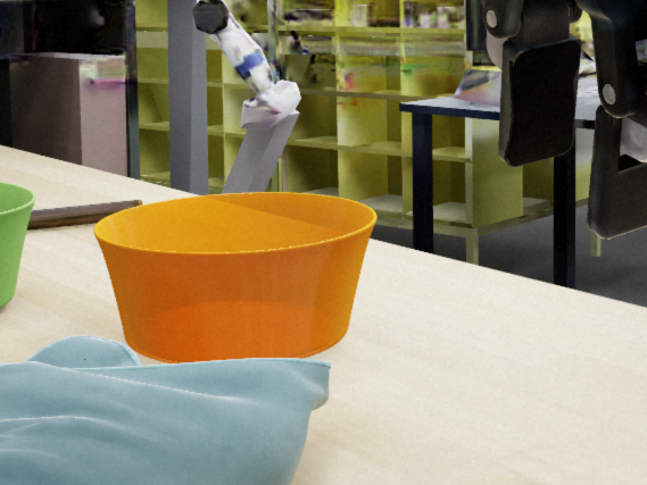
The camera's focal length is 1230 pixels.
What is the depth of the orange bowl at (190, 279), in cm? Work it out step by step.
Physical size: about 9.8 cm
Edges: (111, 281), (360, 272)
Apparent size = sqrt((360 - 111)^2 + (281 - 272)^2) = 249 px
Distance = focal length * physical size / apparent size = 1230 * 9.8 / 249 = 48.4 cm
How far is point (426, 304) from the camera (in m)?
0.563
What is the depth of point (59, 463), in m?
0.255
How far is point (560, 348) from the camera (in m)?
0.496
